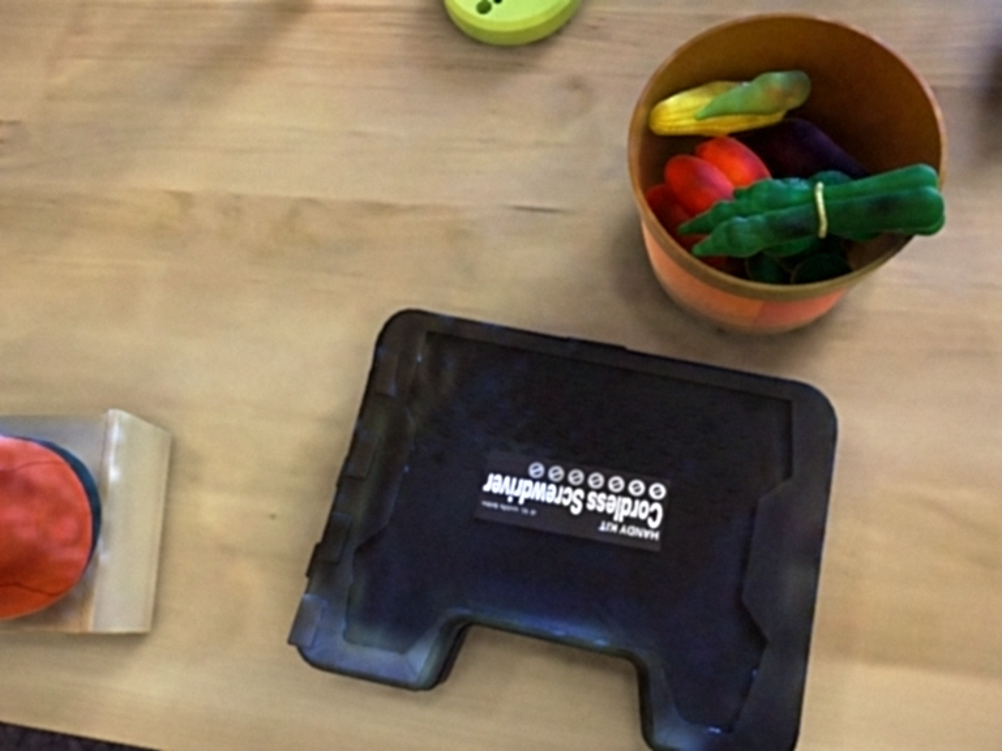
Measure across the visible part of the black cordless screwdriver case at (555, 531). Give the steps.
Real size ≈ 22.2 cm
Edges: (335, 487), (819, 584)
Size in pixels = √((819 - 335)² + (584 - 487)²) = 494 px
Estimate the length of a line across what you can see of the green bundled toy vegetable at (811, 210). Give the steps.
Real size ≈ 10.6 cm
Edges: (679, 226), (941, 196)
Size in pixels = √((941 - 679)² + (226 - 196)²) = 264 px
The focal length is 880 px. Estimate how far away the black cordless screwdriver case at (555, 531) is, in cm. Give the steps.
Depth = focal length × real size / size in pixels = 880 × 22.2 / 494 = 39.5 cm
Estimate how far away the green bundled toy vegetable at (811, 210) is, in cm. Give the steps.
Depth = focal length × real size / size in pixels = 880 × 10.6 / 264 = 35.3 cm
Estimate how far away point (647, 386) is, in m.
0.411
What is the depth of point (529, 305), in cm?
49.5
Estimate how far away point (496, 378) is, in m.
0.423
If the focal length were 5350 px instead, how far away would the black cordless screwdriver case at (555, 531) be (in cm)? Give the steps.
Depth = focal length × real size / size in pixels = 5350 × 22.2 / 494 = 240.4 cm
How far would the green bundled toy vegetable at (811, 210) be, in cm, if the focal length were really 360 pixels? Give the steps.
Depth = focal length × real size / size in pixels = 360 × 10.6 / 264 = 14.5 cm
